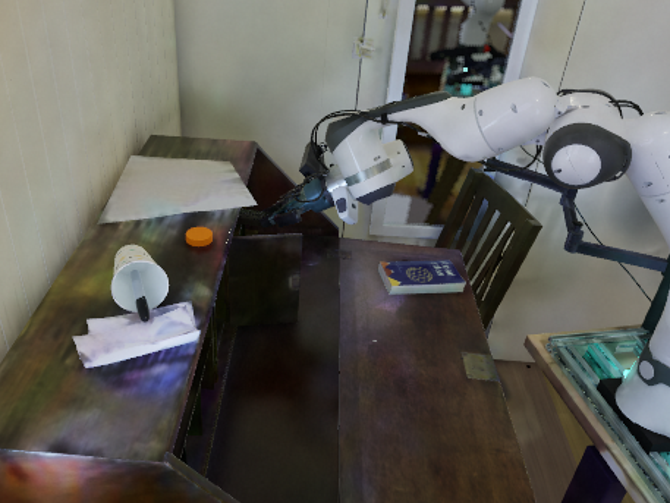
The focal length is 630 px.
Give me the range from the camera to the spot at <44, 19>. Answer: 0.98 meters
What's the distance from my viewpoint to the white paper sheet at <132, 195>? Answer: 1.29 meters
Which of the spot at <563, 141> and the dark blue book at <425, 280> is at the greater distance from the camera? Answer: the dark blue book at <425, 280>
camera to the chair at <516, 216> distance pls Answer: 1.85 meters
Range to the spot at <119, 313>? Answer: 0.97 meters
